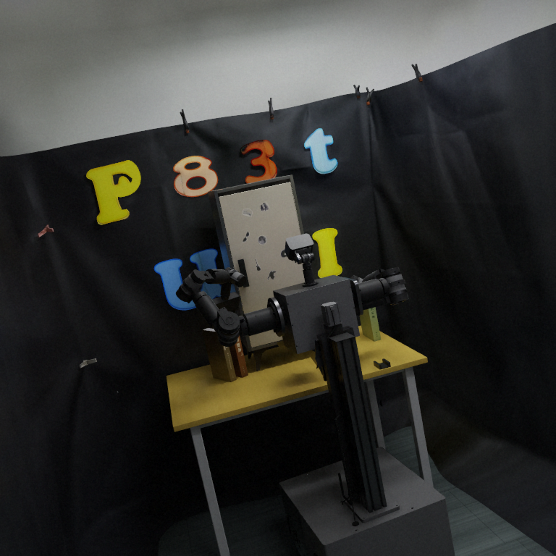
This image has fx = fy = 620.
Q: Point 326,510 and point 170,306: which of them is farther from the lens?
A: point 170,306
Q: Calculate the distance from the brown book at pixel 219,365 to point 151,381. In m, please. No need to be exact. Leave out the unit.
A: 0.6
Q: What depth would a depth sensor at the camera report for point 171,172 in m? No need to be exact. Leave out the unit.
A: 3.4
